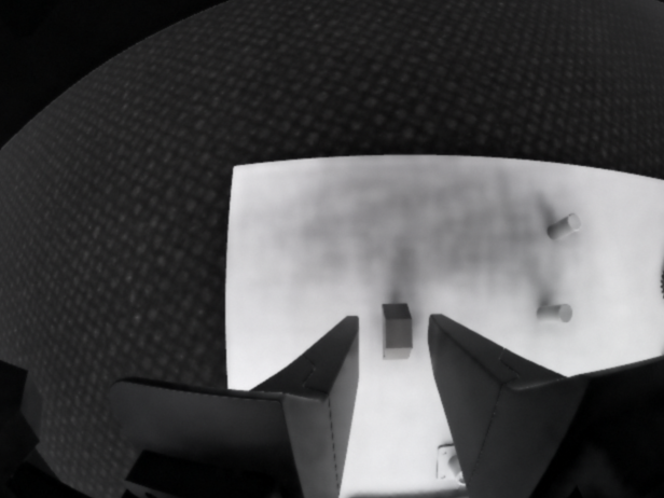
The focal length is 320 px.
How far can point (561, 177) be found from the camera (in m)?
0.13

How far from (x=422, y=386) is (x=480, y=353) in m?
0.06

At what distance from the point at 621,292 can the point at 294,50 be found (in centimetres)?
23.0

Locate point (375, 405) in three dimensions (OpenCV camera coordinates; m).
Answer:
(0.018, 0.065, 0.122)

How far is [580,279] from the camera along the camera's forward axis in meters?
0.12

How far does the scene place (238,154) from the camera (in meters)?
0.16

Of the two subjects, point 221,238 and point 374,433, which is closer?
point 374,433

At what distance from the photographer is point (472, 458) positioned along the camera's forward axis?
0.06 m

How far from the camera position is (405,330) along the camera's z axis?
0.10 m

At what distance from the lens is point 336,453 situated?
0.205ft

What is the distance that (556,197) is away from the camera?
0.13m

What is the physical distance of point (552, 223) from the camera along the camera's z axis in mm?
129

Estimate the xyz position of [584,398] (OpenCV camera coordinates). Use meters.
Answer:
(0.033, 0.019, 0.030)

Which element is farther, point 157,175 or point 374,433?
point 157,175

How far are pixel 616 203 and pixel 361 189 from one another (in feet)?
0.46

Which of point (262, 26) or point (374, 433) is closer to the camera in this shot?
point (374, 433)
